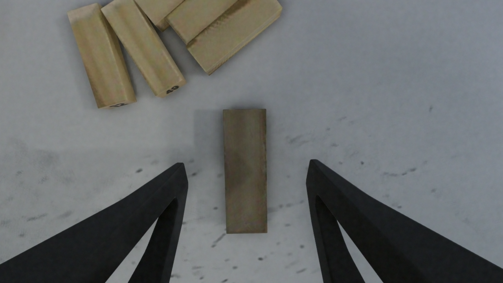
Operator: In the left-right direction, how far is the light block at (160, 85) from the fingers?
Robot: Just about 4.5 cm left.
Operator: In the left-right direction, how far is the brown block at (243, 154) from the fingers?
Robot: Just about 0.2 cm left.
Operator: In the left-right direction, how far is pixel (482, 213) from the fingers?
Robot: Just about 14.0 cm right.
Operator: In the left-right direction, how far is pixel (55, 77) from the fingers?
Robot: Just about 10.7 cm left.
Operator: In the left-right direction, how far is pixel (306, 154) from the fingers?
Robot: Just about 3.4 cm right.
